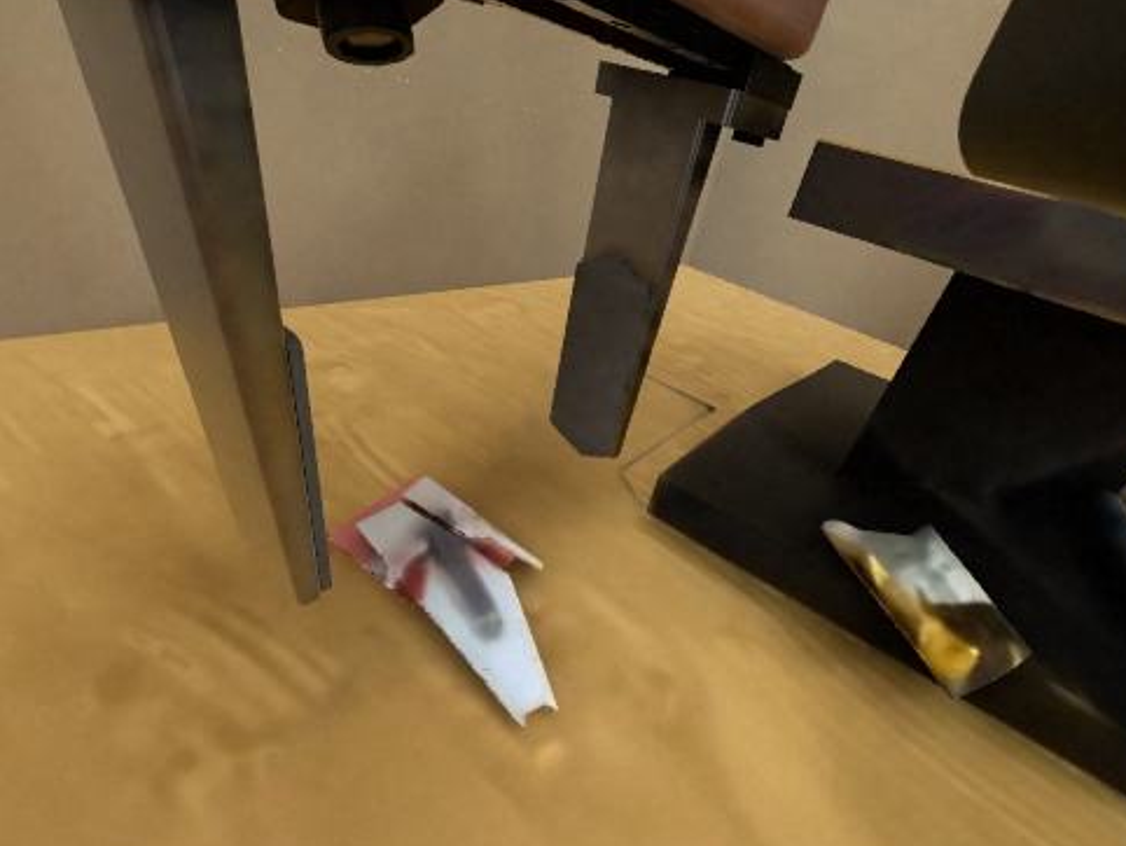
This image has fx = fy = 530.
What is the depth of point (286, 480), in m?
0.08
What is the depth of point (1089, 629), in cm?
16.3
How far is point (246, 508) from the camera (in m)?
0.09
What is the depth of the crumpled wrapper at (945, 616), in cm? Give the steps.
Physical size ≈ 5.0 cm
Endpoints: (881, 533), (994, 679)
Size in the image = √((994 - 881)² + (679 - 533)²) = 185 px
Distance = focal length · physical size / size in the image = 530 · 5.0 / 185 = 14.3 cm
